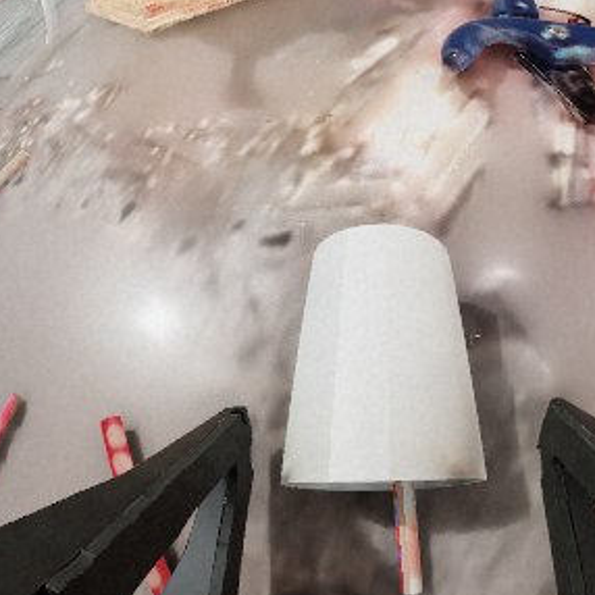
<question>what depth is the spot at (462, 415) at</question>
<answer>8.0 cm.</answer>
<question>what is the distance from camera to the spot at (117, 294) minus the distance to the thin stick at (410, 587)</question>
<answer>5.6 cm.</answer>
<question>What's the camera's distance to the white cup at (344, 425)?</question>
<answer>7.7 cm.</answer>
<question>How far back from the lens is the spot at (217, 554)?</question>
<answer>8.1 cm.</answer>
